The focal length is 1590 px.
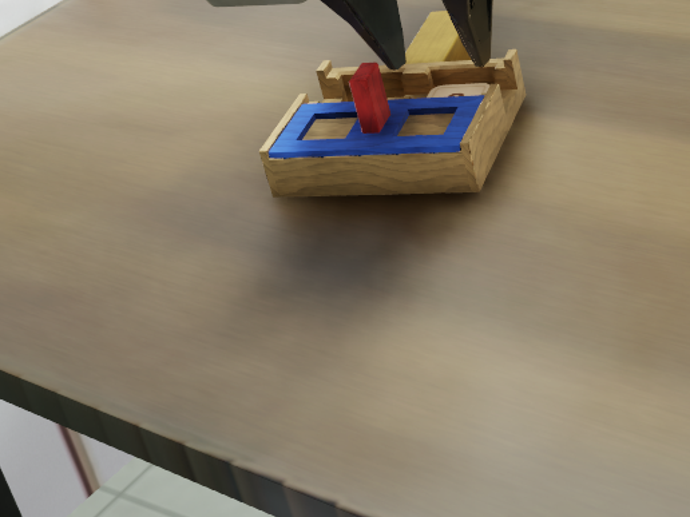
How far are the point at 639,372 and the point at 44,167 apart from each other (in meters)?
0.33

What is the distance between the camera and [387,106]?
641 millimetres

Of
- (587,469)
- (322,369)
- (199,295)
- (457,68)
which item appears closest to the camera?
(587,469)

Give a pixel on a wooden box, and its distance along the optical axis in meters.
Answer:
(395, 131), 0.633 meters

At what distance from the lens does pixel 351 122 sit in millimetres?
655

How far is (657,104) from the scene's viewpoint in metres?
0.65

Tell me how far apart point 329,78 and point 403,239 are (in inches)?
4.70

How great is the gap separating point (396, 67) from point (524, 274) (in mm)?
133

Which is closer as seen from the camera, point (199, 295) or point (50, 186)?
point (199, 295)

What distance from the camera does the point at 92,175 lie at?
71.3 cm

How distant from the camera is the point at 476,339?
0.54 meters

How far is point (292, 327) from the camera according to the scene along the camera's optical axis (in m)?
0.57

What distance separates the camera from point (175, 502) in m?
1.70

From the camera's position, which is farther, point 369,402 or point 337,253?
point 337,253

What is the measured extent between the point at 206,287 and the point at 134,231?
0.07 m

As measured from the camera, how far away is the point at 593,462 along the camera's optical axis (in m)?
0.47

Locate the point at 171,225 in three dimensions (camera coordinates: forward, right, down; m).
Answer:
(0.658, -0.071, -0.014)

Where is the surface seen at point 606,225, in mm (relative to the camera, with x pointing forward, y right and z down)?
(580, 96, -12)
